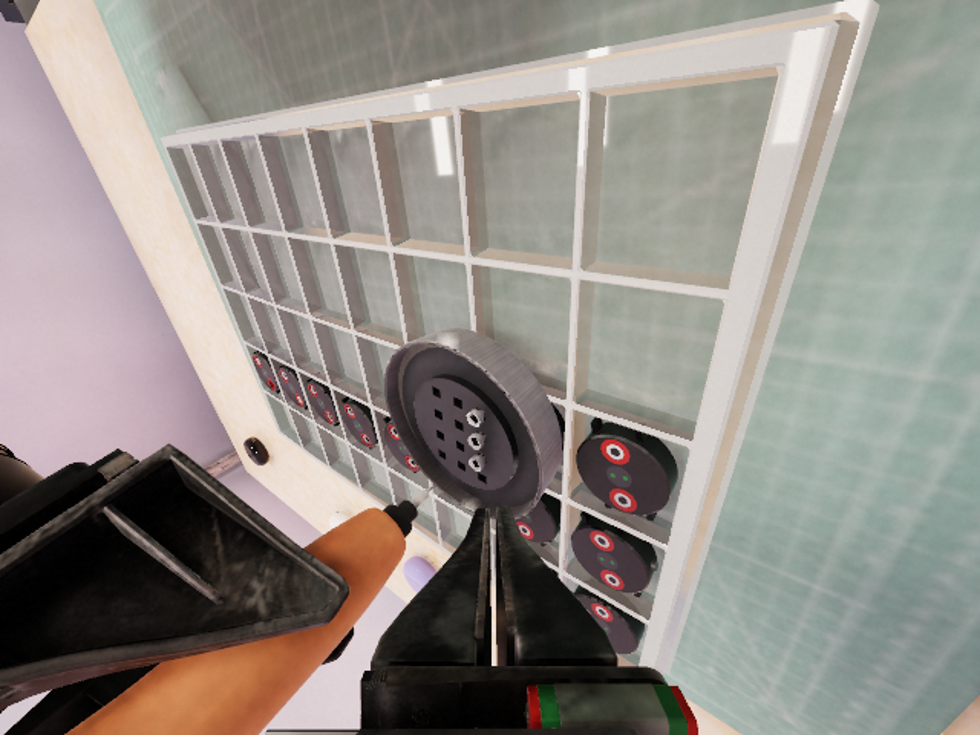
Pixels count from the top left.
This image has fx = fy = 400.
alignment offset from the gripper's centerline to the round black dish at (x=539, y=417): right: 2.1cm; up: 4.6cm
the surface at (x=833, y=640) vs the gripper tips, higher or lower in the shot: lower
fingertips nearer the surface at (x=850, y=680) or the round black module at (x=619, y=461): the round black module at (x=619, y=461)
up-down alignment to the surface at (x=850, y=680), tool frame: down: 6.9cm
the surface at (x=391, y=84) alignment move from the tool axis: left: 4.8cm; up: 20.1cm
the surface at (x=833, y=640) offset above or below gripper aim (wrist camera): down: 4.9cm
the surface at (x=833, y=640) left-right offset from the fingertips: right: 14.7cm
